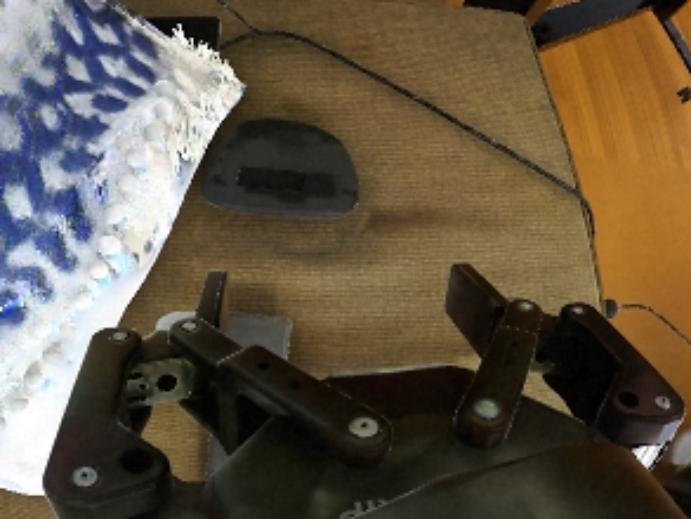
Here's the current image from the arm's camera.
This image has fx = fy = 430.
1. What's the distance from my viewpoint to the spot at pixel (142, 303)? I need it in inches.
I'd say 11.0 inches.
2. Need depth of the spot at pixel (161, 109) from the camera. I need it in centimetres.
Estimated at 22.3 centimetres.
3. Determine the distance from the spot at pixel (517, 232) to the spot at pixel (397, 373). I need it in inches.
Looks like 10.4 inches.
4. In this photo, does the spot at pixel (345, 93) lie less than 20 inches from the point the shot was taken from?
yes
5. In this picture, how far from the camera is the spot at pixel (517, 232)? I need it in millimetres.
The depth is 332 millimetres.
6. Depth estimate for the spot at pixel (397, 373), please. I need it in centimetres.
I'd say 10.4 centimetres.
